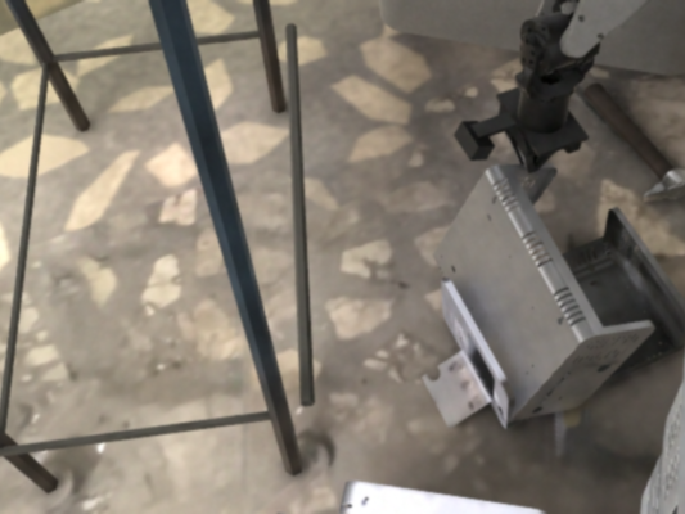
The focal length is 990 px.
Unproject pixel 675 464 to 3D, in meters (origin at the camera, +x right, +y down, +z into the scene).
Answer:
(0.198, 0.123, 0.582)

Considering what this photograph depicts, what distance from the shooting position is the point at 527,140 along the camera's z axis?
113.3 centimetres

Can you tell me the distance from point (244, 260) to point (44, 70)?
0.734 metres

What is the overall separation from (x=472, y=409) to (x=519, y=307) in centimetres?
16.5

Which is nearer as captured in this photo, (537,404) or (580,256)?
(537,404)

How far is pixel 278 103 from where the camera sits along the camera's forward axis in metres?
1.545

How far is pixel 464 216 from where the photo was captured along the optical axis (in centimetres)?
125.2

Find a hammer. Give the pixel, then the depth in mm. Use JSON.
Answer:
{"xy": [652, 157], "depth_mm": 1406}

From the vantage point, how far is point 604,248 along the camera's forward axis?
136.1cm

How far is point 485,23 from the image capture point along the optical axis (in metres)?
1.470

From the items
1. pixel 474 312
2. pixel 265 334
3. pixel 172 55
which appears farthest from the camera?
pixel 474 312

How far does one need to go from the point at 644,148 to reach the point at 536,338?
1.403 feet

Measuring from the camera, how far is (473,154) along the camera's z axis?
3.668ft

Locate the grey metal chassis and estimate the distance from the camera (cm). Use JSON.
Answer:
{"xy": [508, 332], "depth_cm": 119.0}

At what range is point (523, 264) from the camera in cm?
115.3

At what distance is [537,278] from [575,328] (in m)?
0.080

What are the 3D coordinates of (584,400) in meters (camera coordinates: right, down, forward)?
(0.305, 0.181, 1.238)

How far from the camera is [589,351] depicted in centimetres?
110.6

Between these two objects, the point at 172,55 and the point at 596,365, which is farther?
the point at 596,365
